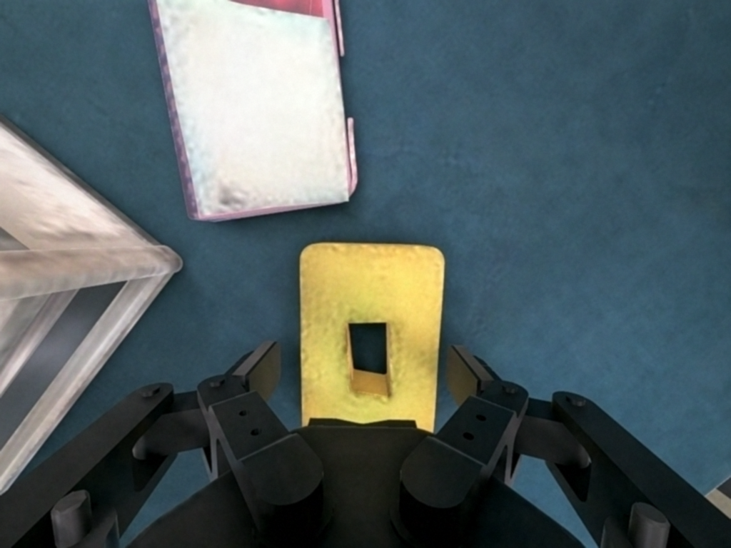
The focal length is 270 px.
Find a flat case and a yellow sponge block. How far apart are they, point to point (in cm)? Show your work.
Flat case: pixel (260, 155), depth ≈ 12.7 cm
Yellow sponge block: pixel (329, 306), depth ≈ 13.5 cm
Gap across the image ≈ 7.8 cm
Depth gap = 13.5 - 12.7 = 0.8 cm
Distance = sqrt(gap across the image^2 + depth gap^2) = sqrt(7.8^2 + 0.8^2) = 7.8 cm
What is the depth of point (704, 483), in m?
0.177
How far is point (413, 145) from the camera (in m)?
0.148
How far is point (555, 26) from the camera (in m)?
0.140
